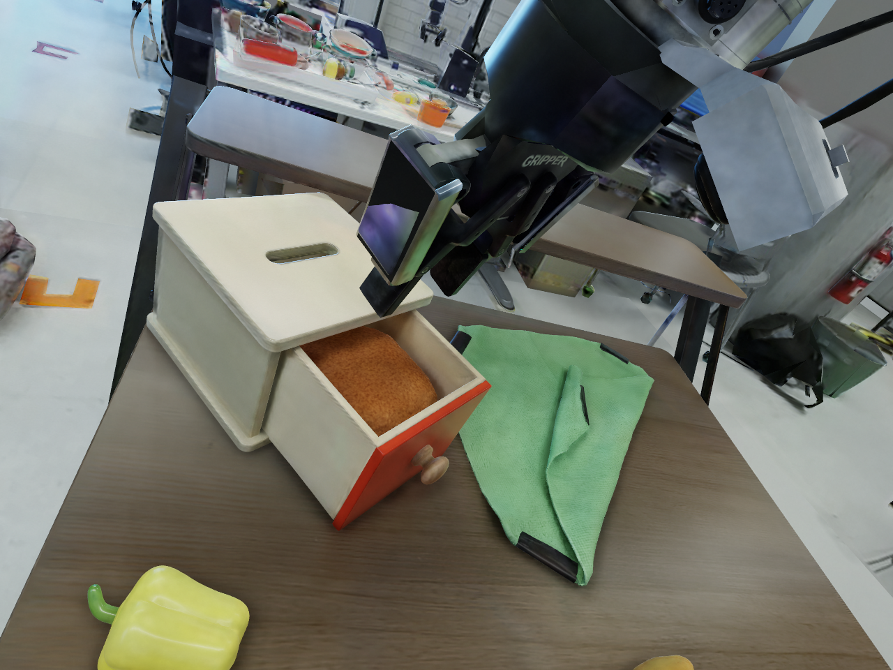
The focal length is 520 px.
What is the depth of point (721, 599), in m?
0.42
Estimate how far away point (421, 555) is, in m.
0.35
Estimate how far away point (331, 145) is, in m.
0.51
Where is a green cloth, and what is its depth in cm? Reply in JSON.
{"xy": [568, 462], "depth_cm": 47.3}
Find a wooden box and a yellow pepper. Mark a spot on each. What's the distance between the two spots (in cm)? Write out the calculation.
Wooden box: at (298, 281), depth: about 35.1 cm
Yellow pepper: at (147, 638), depth: about 22.9 cm
Difference in the image plane: about 17.2 cm
Depth difference = 35.1 - 22.9 = 12.2 cm
Total distance = sqrt(difference in the image plane^2 + depth difference^2) = sqrt(17.2^2 + 12.2^2) = 21.1 cm
